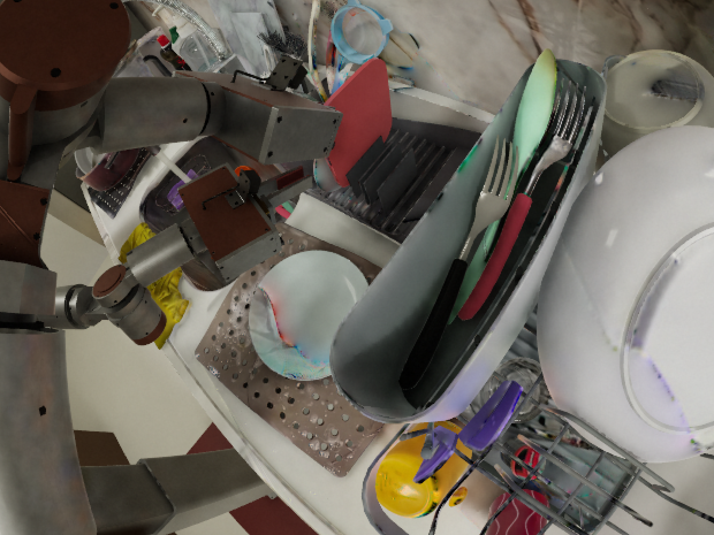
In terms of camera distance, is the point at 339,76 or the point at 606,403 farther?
the point at 339,76

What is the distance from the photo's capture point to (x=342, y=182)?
19.47 inches

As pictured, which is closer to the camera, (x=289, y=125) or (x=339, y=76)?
(x=289, y=125)

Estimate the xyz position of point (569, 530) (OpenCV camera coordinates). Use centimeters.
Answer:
(16.9, 20.1, 15.4)

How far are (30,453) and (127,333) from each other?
1.163 ft

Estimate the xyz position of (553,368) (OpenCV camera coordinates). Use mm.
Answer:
(125, 63, 174)

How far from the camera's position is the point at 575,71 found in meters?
0.180

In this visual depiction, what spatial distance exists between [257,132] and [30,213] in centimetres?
15.7

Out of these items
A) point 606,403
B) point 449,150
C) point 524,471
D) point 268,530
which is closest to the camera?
point 606,403

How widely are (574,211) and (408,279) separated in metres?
0.109

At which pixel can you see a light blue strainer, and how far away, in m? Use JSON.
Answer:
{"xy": [369, 32], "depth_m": 0.428}

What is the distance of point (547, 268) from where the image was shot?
17.8 centimetres

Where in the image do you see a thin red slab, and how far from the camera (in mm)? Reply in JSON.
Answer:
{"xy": [366, 107], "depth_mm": 421}

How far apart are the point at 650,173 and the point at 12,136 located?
283mm

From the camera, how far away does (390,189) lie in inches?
19.30

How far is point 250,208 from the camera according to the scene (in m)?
0.382

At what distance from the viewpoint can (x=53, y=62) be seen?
0.061 m

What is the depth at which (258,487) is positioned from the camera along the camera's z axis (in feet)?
2.342

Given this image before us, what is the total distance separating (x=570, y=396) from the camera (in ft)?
0.532
